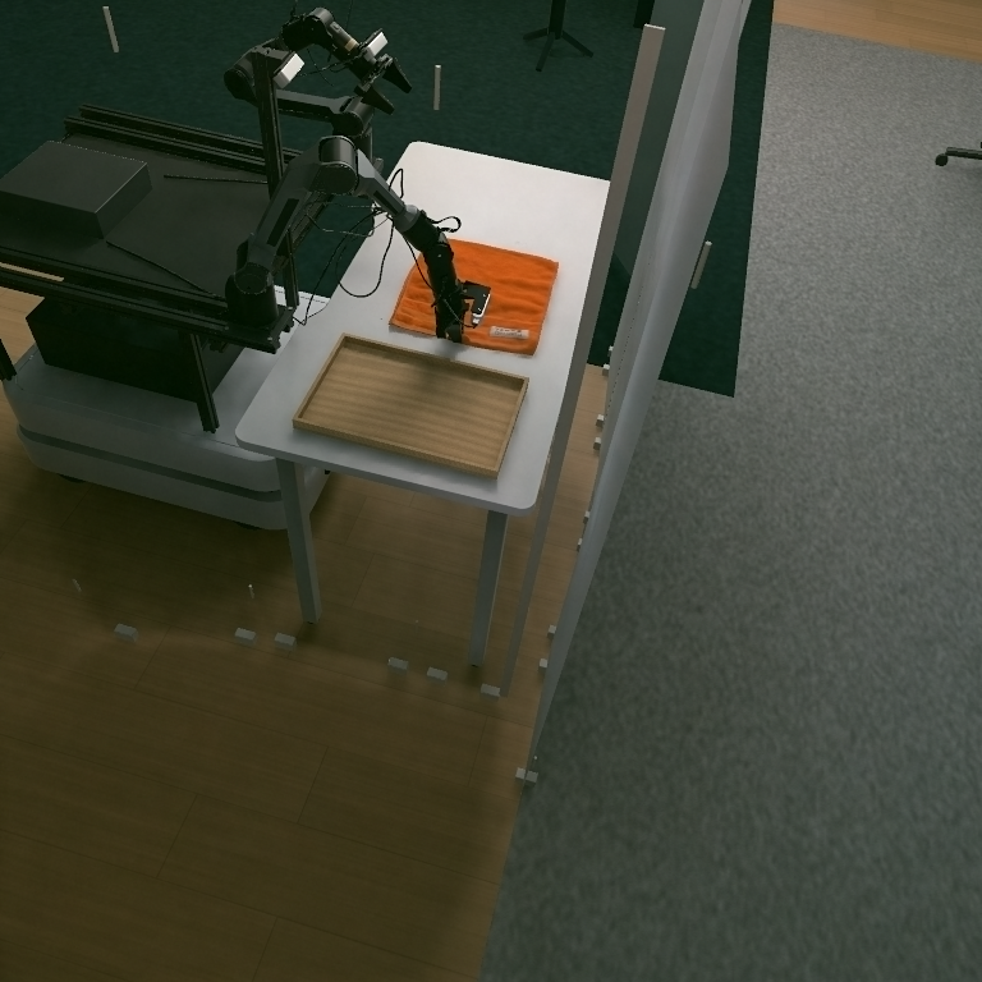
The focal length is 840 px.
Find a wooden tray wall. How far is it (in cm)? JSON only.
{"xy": [313, 427], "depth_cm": 161.2}
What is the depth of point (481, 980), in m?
1.719
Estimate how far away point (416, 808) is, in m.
1.929
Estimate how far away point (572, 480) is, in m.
2.600
